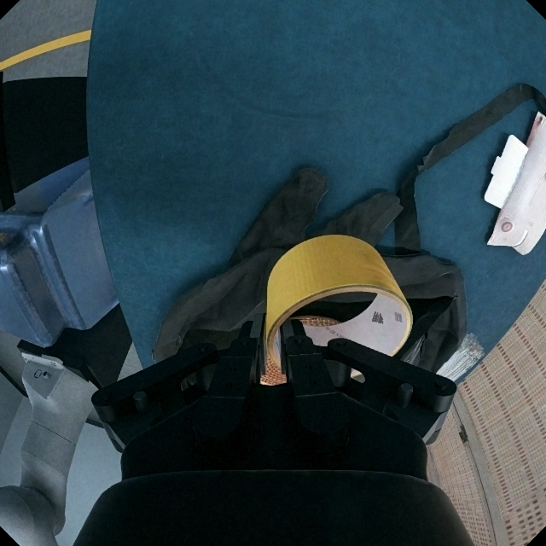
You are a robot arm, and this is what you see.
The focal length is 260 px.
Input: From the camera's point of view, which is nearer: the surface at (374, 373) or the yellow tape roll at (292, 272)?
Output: Looks like the surface at (374, 373).
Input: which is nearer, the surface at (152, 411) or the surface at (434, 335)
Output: That would be the surface at (152, 411).
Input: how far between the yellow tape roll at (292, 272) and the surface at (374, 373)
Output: It comes to 72mm.
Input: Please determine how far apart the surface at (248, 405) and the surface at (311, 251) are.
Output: That's roughly 94mm.
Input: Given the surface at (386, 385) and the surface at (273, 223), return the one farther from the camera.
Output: I think the surface at (273, 223).
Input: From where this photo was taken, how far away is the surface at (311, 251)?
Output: About 144mm from the camera.
